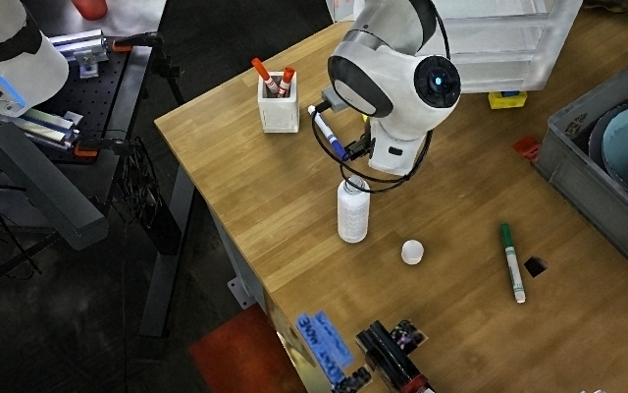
What's the camera's distance to the spot at (67, 92), in millimetres?
1170 mm
Depth comparison between the white spray can at (348, 230) and the spot at (180, 231): which is farther?
The spot at (180, 231)
Give the depth of the spot at (407, 357) relative to the camera. Measure in millimetres.
877 mm
Which of the spot at (155, 349) or the spot at (471, 180) is the shorter distance from the camera?
The spot at (471, 180)
Report the depth value at the spot at (133, 240). Measure in millimetres.
1883 mm
